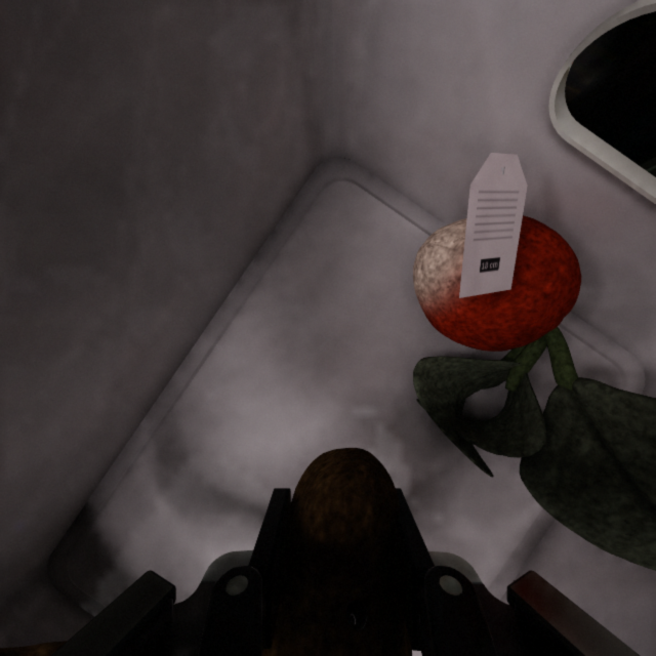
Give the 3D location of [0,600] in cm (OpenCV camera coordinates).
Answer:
(-19.8, 16.5, 16.1)

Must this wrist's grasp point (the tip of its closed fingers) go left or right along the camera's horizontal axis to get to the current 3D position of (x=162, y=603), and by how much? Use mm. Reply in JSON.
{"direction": "left", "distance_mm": 41}

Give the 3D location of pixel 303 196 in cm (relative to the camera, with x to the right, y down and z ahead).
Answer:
(-1.7, -9.1, 18.4)

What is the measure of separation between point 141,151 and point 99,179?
1.5 cm

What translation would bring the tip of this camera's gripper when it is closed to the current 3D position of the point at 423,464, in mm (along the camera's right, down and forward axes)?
(62, 19, 73)

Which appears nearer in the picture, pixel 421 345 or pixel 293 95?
pixel 293 95

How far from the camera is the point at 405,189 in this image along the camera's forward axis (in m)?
0.176

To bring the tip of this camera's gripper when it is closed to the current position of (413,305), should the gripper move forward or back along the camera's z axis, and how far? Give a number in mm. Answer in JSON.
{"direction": "forward", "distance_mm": 72}

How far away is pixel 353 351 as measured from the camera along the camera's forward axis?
18.2 cm

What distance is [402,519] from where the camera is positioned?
0.090m

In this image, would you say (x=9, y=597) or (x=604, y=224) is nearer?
(x=604, y=224)

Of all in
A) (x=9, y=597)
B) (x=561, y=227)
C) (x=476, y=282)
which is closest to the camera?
(x=476, y=282)

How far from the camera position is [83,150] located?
0.066 m

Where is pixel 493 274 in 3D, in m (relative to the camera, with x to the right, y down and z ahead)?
(0.064, -0.021, 0.104)

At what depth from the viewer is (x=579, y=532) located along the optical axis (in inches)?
4.81

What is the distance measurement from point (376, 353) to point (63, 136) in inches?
6.50

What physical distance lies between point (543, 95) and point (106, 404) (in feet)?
0.738

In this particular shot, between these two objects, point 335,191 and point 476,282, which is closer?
point 476,282

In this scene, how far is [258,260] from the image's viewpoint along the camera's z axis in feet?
0.605

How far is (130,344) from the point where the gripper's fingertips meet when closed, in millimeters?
119

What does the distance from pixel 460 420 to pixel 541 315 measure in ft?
0.274

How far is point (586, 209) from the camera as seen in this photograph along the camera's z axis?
4.47 inches

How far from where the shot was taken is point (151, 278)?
0.366ft

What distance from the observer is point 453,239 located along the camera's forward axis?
0.130 m

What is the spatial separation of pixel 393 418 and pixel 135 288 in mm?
163

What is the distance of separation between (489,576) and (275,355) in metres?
0.212

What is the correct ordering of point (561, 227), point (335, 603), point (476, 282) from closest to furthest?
point (335, 603) < point (476, 282) < point (561, 227)
